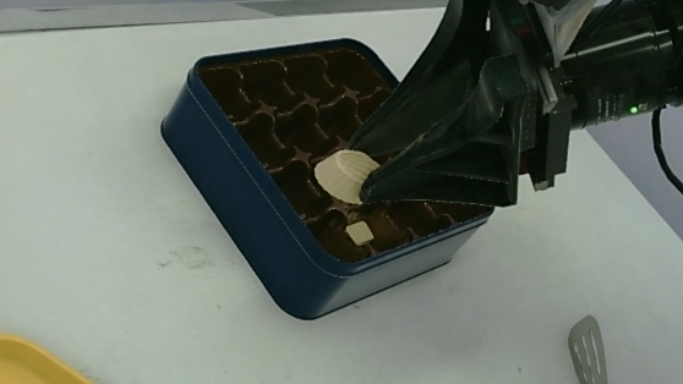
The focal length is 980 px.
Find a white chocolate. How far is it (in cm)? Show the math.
Location: (342, 175)
Edges: (333, 195), (355, 151)
Size in the image = sqrt((355 - 333)**2 + (195 - 151)**2) = 49 px
Real size ~ 2.6 cm
Distance = focal length * real size / size in the image = 980 * 2.6 / 49 = 52.0 cm
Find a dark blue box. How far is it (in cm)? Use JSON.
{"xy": [256, 234], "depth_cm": 63.2}
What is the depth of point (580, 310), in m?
0.780
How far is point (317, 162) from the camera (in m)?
0.679
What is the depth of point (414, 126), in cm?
51.6
